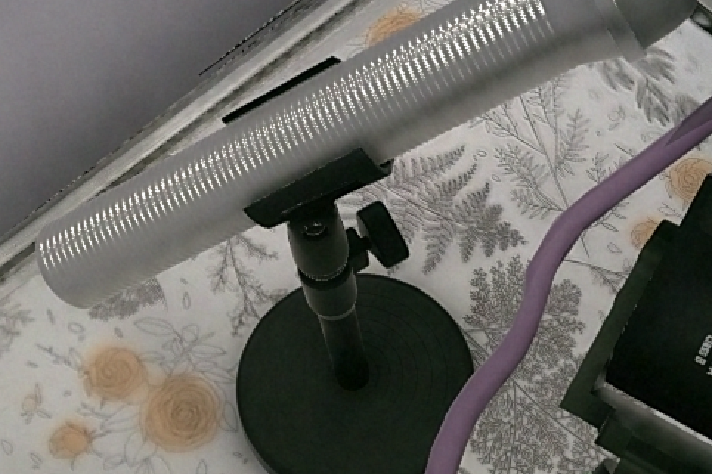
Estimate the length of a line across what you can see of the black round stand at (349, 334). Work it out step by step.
Real size ≈ 10.3 cm
Edge pixels: (236, 380), (435, 300)
Size in pixels = √((435 - 236)² + (380 - 300)²) = 214 px
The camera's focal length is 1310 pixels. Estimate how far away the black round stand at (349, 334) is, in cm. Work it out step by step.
Distance = focal length × real size / size in pixels = 1310 × 10.3 / 214 = 63.1 cm
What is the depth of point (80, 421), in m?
0.64
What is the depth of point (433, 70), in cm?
39.9
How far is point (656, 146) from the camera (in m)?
0.31
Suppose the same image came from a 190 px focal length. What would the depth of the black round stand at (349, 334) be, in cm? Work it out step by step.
Distance = focal length × real size / size in pixels = 190 × 10.3 / 214 = 9.1 cm
